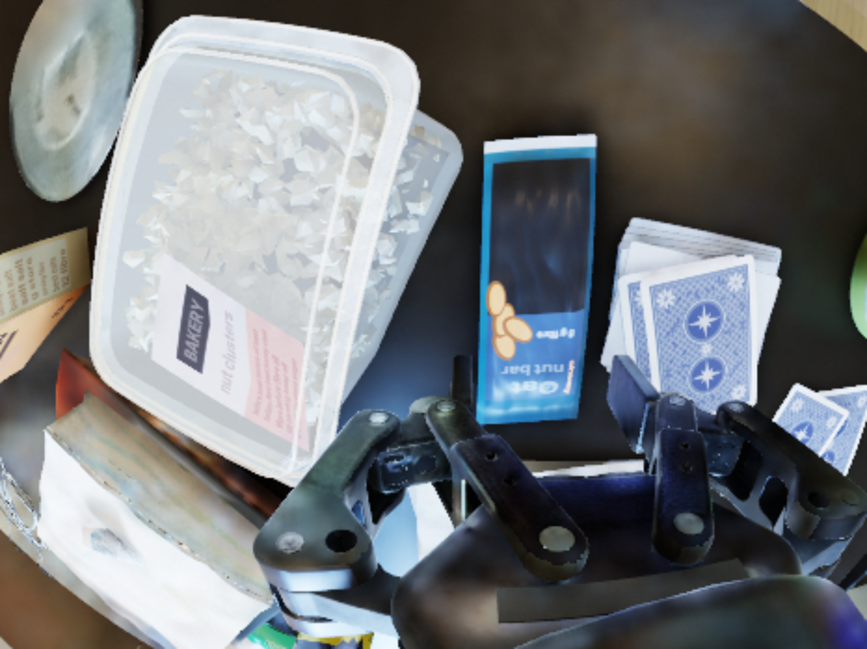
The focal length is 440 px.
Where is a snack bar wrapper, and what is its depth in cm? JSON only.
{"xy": [523, 339], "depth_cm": 19.8}
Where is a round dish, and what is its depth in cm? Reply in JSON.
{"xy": [73, 142], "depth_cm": 18.3}
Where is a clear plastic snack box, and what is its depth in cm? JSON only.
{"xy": [289, 240], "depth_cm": 12.9}
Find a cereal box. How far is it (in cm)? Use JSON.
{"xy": [41, 287], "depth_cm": 17.2}
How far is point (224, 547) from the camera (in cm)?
20.5
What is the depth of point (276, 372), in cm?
14.5
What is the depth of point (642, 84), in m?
0.17
